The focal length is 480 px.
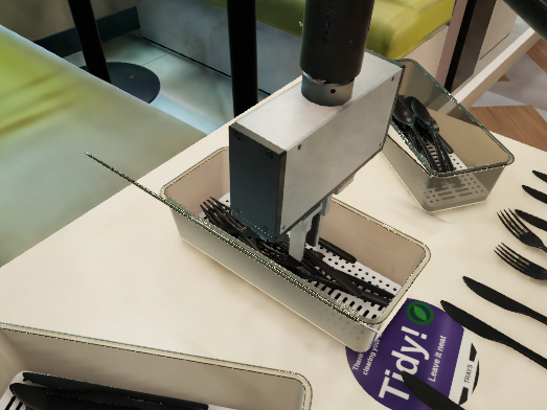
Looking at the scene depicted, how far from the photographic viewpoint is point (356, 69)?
31.2 centimetres

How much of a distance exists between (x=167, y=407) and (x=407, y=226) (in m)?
0.322

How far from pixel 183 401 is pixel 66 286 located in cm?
18.5

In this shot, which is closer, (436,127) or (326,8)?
(326,8)

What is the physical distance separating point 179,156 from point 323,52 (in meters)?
0.381

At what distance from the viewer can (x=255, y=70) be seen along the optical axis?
53.10 inches

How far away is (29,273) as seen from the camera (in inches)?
19.70

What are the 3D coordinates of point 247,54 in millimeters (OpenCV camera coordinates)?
(-69, -399, 1299)

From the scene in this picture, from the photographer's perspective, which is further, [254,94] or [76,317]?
[254,94]

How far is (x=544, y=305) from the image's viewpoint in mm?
468

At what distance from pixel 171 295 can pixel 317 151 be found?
0.782ft

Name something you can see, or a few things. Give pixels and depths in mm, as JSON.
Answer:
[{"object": "black knife", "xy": [112, 400], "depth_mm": 383}, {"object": "translucent cutlery tray", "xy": [459, 189], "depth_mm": 545}]

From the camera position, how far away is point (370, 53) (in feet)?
1.259

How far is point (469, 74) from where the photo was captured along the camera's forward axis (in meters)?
2.074

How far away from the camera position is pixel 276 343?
0.439 m

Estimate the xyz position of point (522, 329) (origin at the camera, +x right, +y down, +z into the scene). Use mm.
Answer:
(238, 120, 448)

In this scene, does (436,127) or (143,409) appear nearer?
(143,409)

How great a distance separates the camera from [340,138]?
13.59 inches
